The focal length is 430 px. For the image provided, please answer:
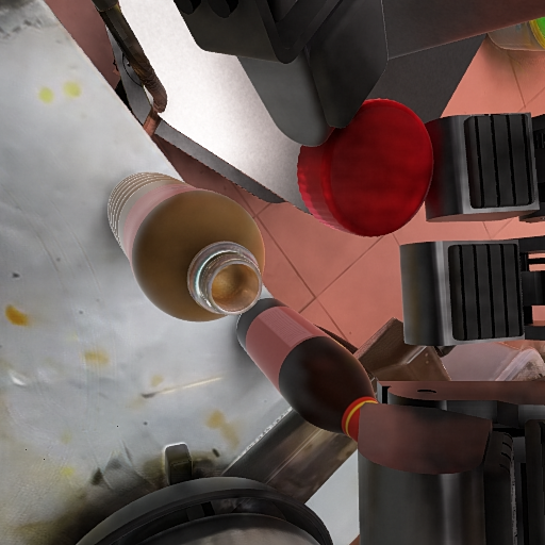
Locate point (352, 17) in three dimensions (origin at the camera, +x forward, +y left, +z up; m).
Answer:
(0.070, -0.013, 0.041)

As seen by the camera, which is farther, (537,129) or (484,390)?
(537,129)

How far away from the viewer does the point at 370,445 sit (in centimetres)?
4.9

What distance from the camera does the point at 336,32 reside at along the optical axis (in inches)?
2.70

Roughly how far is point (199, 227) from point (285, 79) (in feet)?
0.463

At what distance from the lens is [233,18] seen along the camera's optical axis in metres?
0.062

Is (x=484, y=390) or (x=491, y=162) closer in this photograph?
(x=484, y=390)

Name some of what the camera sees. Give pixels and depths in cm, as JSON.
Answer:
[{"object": "small dark sauce bottle", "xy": [333, 391], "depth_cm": 33.8}, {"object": "large brown bottle", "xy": [161, 231], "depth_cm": 21.4}]

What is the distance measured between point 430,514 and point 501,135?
0.085 m

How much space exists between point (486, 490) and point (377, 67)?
72 mm

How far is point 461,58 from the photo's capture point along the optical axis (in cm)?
72.0

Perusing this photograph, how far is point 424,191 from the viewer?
0.330ft

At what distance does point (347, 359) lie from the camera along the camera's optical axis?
362mm

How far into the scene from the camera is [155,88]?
451 millimetres

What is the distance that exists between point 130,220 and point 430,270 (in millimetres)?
214

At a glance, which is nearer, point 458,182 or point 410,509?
point 410,509

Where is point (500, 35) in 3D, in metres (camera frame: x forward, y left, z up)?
(1.188, -0.624, 0.648)

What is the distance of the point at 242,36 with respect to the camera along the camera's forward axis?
0.210 ft
